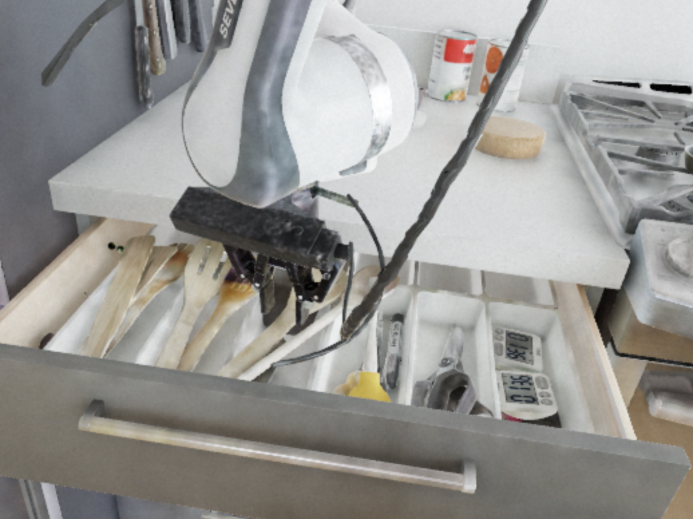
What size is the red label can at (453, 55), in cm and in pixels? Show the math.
Real size ≈ 12.8 cm
Edges: (446, 101), (457, 30)
Size in the image = √((457 - 446)² + (101 - 30)²) = 72 px
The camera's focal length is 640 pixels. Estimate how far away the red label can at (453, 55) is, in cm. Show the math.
Distance = focal length · real size / size in the image = 640 · 12.8 / 72 = 113.8 cm
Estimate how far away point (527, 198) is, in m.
0.825
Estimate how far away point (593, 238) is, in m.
0.740
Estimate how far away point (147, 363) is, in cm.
68.8
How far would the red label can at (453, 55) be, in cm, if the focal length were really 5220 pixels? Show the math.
Distance = focal length · real size / size in the image = 5220 · 12.8 / 72 = 928.0 cm
